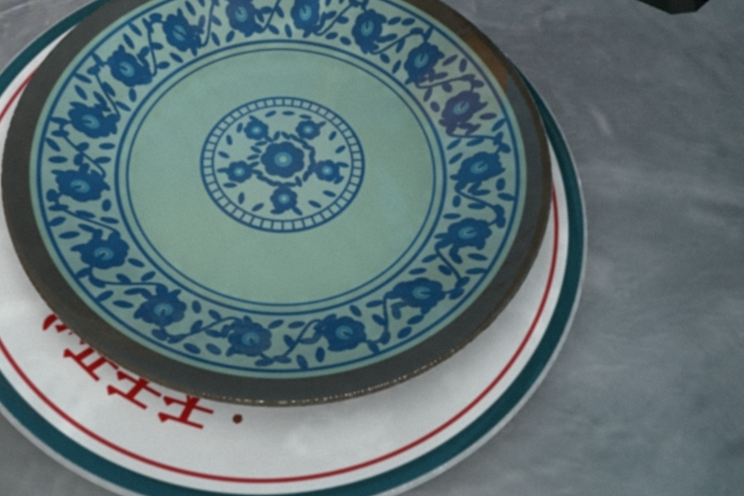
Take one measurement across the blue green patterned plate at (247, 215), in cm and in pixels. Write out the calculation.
True size ≈ 14.3 cm
Edge pixels: (1, 181), (552, 181)
Apparent size = 552 − 1 = 551 px
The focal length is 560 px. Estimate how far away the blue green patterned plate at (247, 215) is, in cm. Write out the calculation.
Depth = focal length × true size / apparent size = 560 × 14.3 / 551 = 14.5 cm
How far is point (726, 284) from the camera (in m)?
0.170
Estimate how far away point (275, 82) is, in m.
0.186
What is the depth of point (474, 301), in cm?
13.0
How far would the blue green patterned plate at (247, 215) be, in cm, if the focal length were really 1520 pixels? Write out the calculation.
Depth = focal length × true size / apparent size = 1520 × 14.3 / 551 = 39.4 cm
